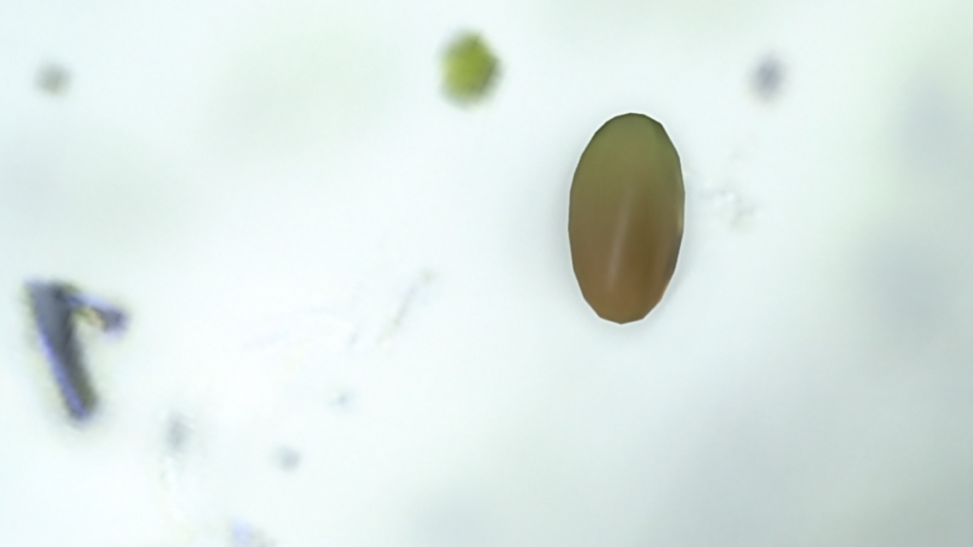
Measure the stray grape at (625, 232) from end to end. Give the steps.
True span ≈ 2.7 cm
Edge pixels: (622, 324), (630, 113)
Span in the image = √((630 - 622)² + (324 - 113)²) = 211 px
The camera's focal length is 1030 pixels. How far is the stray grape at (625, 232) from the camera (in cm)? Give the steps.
Depth = focal length · true span / span in the image = 1030 · 2.7 / 211 = 13.2 cm
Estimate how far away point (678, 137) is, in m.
0.133
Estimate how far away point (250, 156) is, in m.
0.137
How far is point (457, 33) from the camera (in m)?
0.131
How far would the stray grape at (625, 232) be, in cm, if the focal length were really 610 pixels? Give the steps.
Depth = focal length · true span / span in the image = 610 · 2.7 / 211 = 7.8 cm
